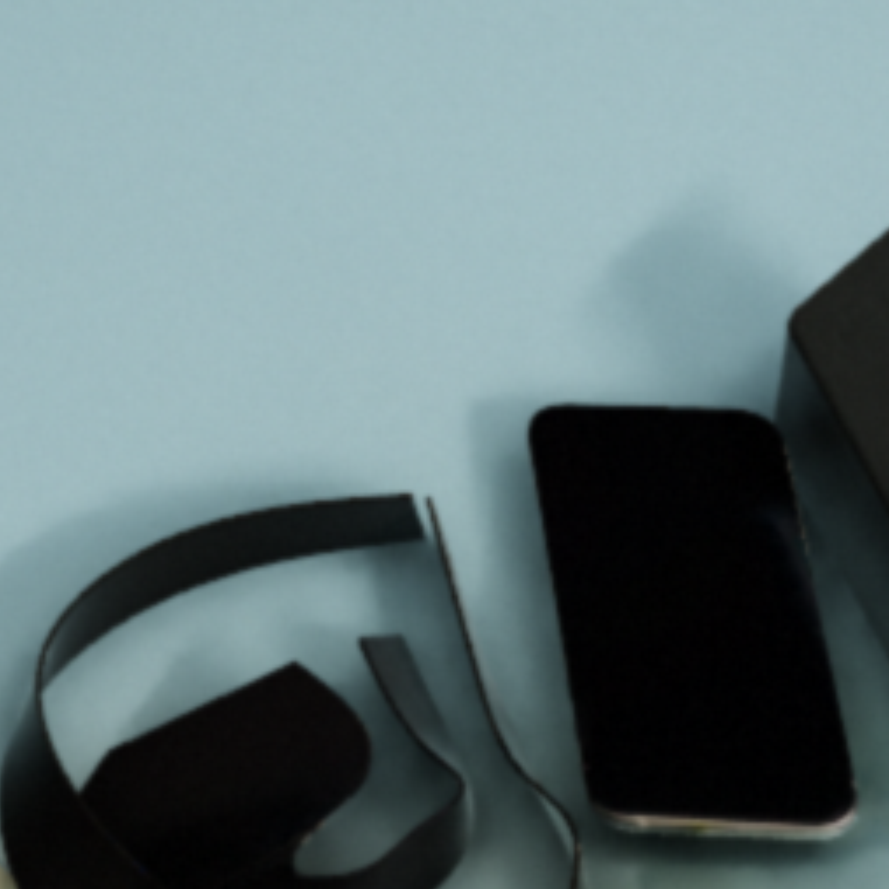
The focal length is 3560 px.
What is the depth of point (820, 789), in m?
1.019
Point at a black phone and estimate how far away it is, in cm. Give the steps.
Location: (726, 603)
Opposite edges: (560, 643), (818, 600)
Size in the image = √((818 − 560)² + (643 − 600)²) = 262 px
Physical size ≈ 7.7 cm
Depth = focal length × physical size ÷ size in the image = 3560 × 7.7 ÷ 262 = 104.6 cm
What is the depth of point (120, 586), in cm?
106.9
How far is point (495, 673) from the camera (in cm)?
107.1
